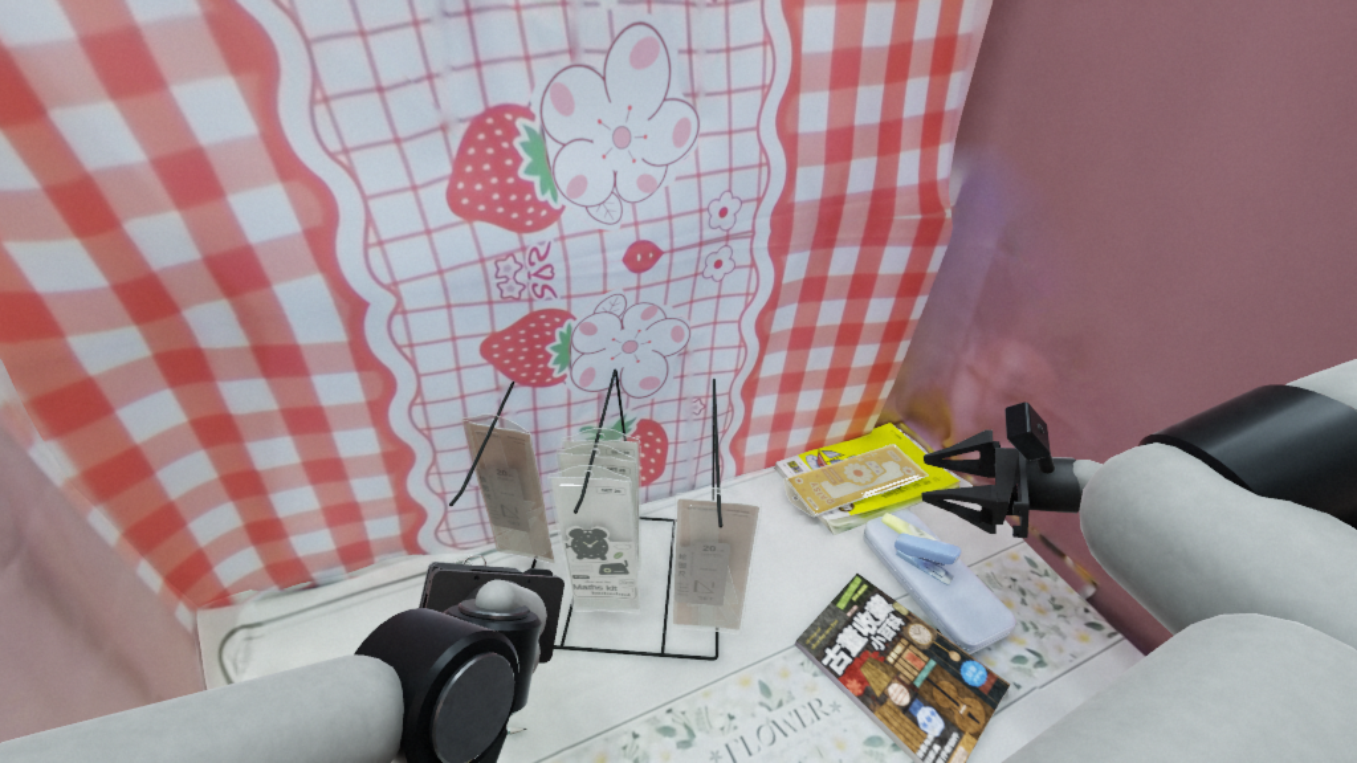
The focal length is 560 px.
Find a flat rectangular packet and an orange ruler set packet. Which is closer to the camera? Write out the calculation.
Flat rectangular packet: pixel (730, 550), depth ≈ 57.5 cm
Orange ruler set packet: pixel (815, 496), depth ≈ 86.9 cm
Depths: 57.5 < 86.9
Closer to the camera: flat rectangular packet
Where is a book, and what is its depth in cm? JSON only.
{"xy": [900, 659], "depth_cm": 66.9}
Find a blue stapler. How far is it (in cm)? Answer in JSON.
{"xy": [920, 550], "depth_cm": 73.9}
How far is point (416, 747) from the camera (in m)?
0.235
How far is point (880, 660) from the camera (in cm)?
66.9
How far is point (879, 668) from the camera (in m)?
0.662
